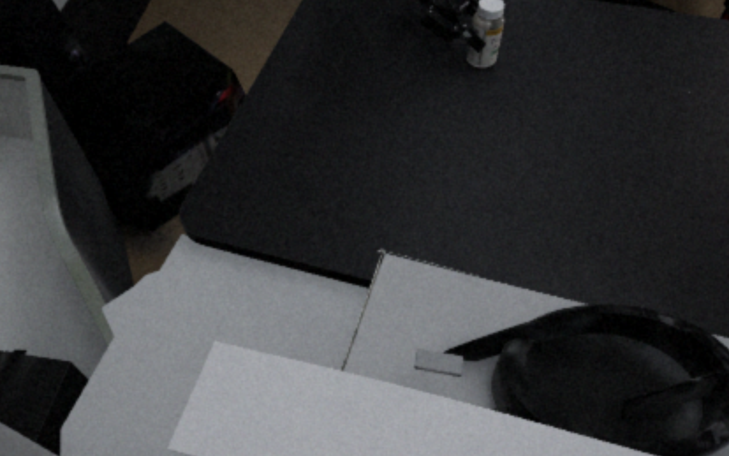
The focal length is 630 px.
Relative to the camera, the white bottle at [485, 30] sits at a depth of 98.7cm.
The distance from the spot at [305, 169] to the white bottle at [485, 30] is 35.9cm.
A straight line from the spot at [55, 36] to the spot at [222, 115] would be 46.9cm long.
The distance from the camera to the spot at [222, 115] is 171.7cm.
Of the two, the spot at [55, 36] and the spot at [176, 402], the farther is the spot at [55, 36].
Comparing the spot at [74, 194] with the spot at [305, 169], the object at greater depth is the spot at [74, 194].
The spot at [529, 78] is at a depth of 104.1cm.
